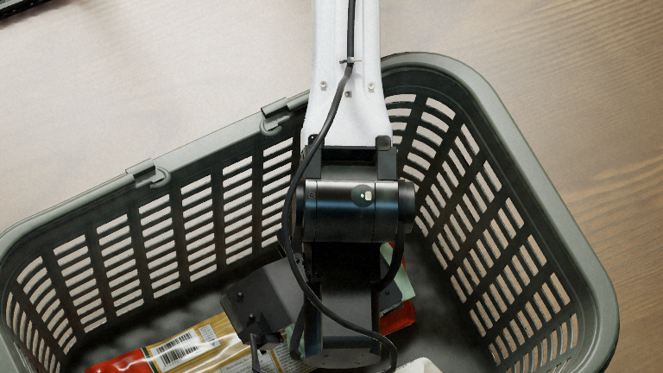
Tell me how far into the scene pixel (368, 181) sits, measured from the camera. [m] 1.09m.
What's the range from the camera to the dark grey plastic basket at pixel (542, 206), in m? 1.17m.
If I'm looking through this camera, how far away is pixel (565, 163), in m? 1.49m.
